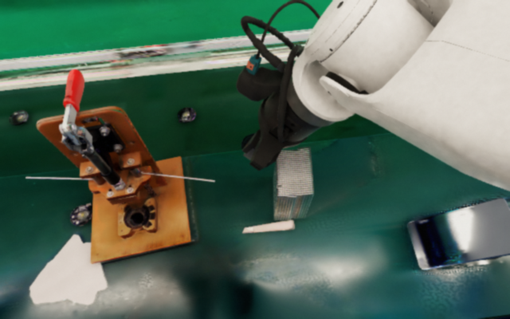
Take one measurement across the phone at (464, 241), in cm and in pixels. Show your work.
True size ≈ 8.7 cm
Edge pixels: (456, 209), (470, 262)
Apparent size = √((470 - 456)² + (262 - 209)²) = 55 px
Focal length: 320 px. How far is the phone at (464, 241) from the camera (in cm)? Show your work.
Depth = focal length · true size / apparent size = 320 · 8.7 / 55 = 50.6 cm
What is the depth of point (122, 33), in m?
0.79
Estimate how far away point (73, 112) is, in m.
0.41
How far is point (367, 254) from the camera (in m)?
0.59
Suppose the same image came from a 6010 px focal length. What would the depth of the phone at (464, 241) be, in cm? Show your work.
Depth = focal length · true size / apparent size = 6010 · 8.7 / 55 = 950.7 cm
